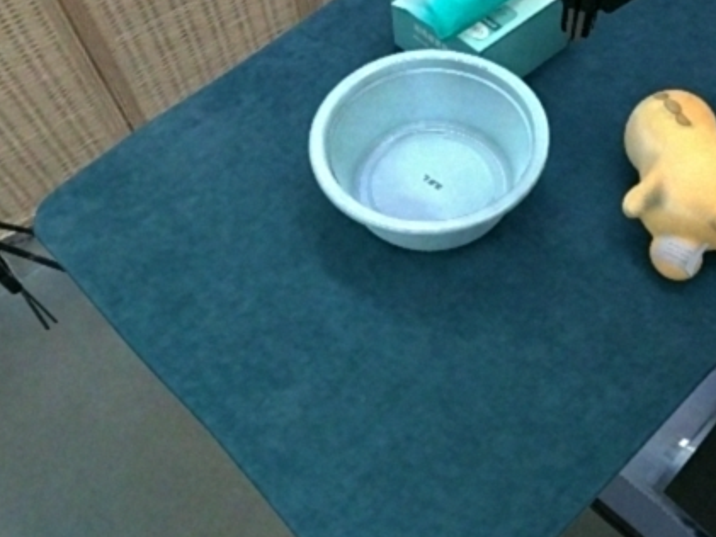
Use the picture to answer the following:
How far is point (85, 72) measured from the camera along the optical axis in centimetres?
161.1

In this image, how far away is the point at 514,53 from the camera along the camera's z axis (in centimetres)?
95.6

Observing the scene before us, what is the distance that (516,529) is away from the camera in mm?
713

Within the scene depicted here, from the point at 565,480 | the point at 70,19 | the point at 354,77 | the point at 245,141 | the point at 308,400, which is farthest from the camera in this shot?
the point at 70,19

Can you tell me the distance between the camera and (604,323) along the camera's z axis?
0.81 m

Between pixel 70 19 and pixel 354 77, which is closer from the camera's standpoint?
pixel 354 77

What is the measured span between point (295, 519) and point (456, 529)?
152 millimetres

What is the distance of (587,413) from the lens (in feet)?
2.50

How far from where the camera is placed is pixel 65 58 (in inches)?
61.68

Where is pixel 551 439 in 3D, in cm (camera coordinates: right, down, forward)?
(18.7, 16.5, 75.3)

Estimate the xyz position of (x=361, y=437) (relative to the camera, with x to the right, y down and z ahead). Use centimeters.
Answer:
(0.4, 16.7, 77.6)

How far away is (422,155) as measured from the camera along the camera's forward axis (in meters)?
0.95

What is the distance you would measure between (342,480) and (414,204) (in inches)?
12.91

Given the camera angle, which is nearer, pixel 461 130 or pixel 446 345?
pixel 446 345

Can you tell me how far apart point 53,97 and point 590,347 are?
1262 mm

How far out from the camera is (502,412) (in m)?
0.77

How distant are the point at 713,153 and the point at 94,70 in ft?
4.11
